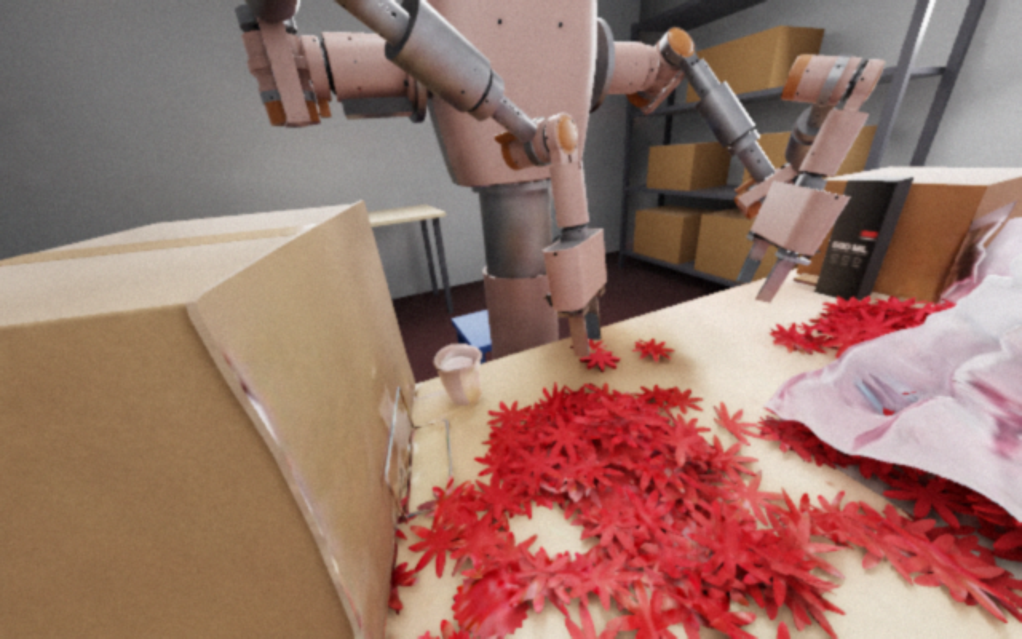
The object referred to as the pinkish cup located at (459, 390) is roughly 9 cm long.
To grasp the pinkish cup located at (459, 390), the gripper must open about 6 cm.
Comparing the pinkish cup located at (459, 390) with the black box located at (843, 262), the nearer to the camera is the pinkish cup.
